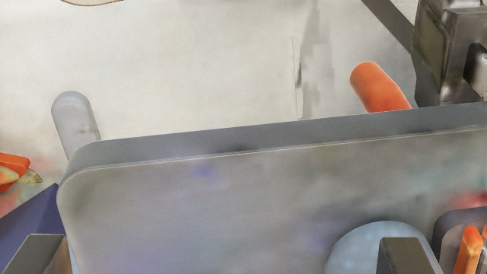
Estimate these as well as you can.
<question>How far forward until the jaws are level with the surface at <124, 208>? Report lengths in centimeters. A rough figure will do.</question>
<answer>9 centimeters</answer>
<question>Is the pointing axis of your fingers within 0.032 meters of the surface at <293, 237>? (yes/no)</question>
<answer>no</answer>
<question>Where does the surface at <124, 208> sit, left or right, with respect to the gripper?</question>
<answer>left</answer>
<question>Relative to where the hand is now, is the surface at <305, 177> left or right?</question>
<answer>right</answer>
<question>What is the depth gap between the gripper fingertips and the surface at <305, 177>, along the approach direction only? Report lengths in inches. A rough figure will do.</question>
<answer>4 inches</answer>
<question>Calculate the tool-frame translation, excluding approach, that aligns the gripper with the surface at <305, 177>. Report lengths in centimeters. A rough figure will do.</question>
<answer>3 centimeters right, 3 centimeters down</answer>
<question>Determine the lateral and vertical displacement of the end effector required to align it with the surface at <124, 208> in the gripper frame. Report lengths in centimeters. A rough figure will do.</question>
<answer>4 centimeters left, 4 centimeters down</answer>
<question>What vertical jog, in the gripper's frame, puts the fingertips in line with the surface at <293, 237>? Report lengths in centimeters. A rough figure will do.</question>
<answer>6 centimeters down</answer>
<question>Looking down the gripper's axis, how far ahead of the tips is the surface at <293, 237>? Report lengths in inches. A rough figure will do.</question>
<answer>4 inches</answer>
